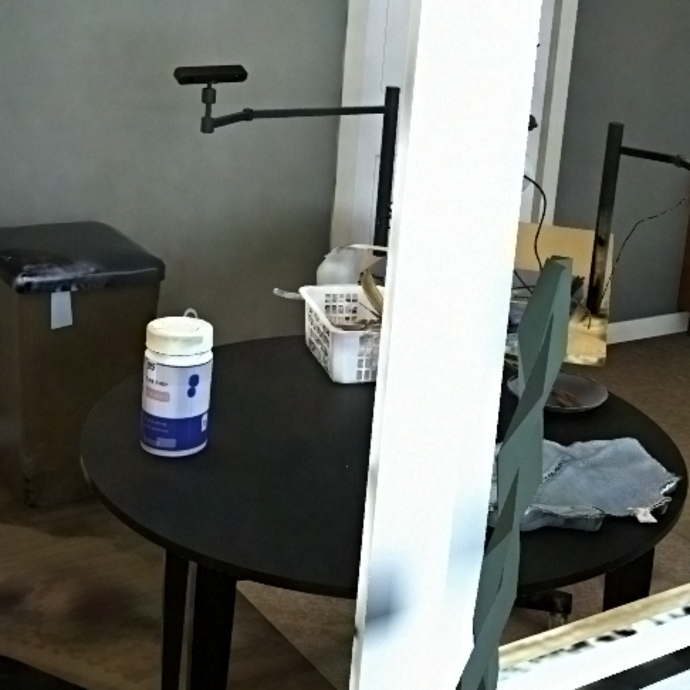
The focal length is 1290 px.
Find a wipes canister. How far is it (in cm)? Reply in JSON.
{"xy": [181, 406], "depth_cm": 212.7}
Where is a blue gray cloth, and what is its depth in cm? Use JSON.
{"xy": [579, 489], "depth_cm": 215.4}
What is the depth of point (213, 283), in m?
4.108
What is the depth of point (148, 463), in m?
2.116
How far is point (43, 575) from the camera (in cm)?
315.7
